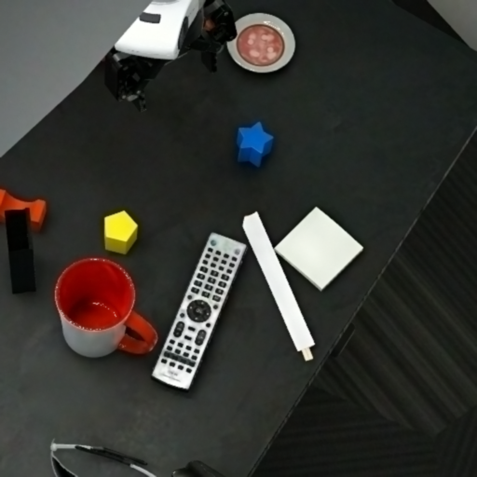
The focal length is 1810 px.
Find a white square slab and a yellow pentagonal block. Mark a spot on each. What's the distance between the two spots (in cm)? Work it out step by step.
White square slab: pixel (328, 242), depth ≈ 222.4 cm
Yellow pentagonal block: pixel (115, 225), depth ≈ 217.7 cm
Offset in the image plane ≈ 25.8 cm
Depth offset = 222.4 - 217.7 = 4.7 cm
Distance = √(offset in the image plane² + depth offset²) = √(25.8² + 4.7²) = 26.2 cm
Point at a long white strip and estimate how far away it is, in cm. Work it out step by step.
Pixel: (274, 280)
Edges: (248, 215), (311, 359)
Span in the image = √((311 - 248)² + (359 - 215)²) = 157 px
True span ≈ 20.1 cm
Distance from the camera = focal length × true span / span in the image = 1810 × 20.1 / 157 = 231.7 cm
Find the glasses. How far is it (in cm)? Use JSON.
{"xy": [59, 469], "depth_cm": 206.0}
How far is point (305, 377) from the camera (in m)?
2.160
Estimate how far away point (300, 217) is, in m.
2.247
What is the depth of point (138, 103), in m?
1.954
